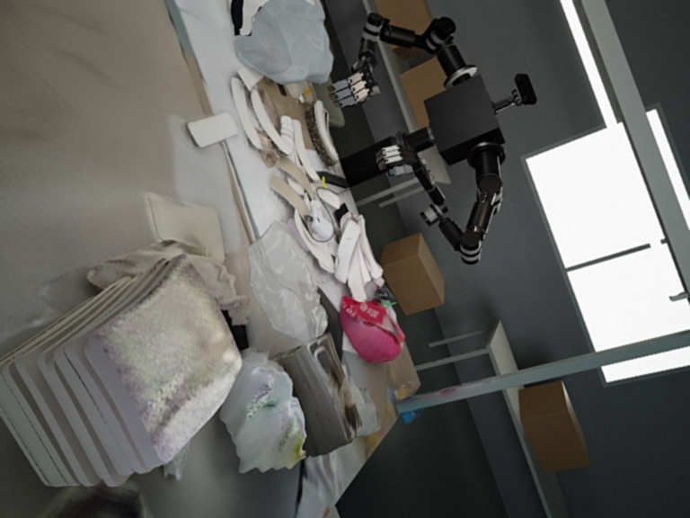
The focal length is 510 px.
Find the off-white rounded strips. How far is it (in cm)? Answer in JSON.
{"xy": [364, 245], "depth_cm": 201.6}
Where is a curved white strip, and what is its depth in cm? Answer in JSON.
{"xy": [260, 111], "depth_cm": 173.5}
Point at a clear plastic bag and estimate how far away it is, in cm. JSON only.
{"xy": [306, 317], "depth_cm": 139.2}
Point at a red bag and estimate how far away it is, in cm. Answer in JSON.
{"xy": [372, 335], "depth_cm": 177.2}
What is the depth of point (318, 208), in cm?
184.7
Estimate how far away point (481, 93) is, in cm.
226.2
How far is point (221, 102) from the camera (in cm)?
154.6
